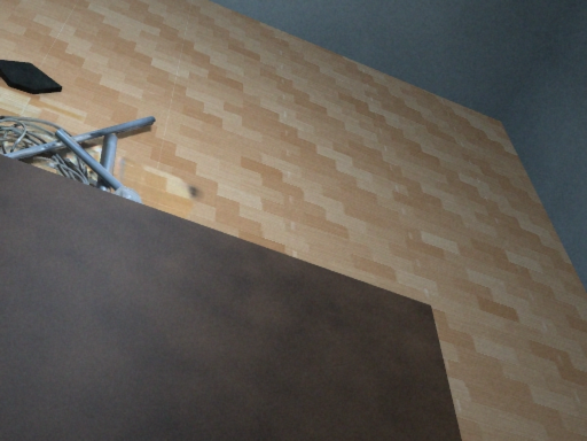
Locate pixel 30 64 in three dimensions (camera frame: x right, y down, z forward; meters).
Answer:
(-0.871, -0.514, 2.639)

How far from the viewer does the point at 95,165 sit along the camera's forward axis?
2.250 meters

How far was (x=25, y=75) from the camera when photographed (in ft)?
8.440

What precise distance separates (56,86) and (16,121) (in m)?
0.328

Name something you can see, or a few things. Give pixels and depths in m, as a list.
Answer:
- long grey pipe [107, 176]: 2.235 m
- grey coiled hose [4, 139]: 2.234 m

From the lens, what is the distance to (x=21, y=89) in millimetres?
2522

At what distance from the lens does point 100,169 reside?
7.366ft

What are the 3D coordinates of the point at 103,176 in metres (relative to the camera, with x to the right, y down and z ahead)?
(-0.533, -0.124, 2.237)

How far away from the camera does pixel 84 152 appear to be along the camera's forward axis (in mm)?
2272

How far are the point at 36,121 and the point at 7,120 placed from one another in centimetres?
9.5

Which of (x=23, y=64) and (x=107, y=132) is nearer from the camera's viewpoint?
(x=107, y=132)

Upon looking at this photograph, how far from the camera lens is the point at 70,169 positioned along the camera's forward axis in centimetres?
225.7

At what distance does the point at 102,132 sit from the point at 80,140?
0.305 ft

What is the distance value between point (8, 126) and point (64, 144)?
16.6 centimetres

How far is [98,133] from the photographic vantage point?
2423 millimetres

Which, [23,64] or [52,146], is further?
[23,64]

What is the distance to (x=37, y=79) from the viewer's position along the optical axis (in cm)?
257.9

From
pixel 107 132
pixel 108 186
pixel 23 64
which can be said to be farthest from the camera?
pixel 23 64
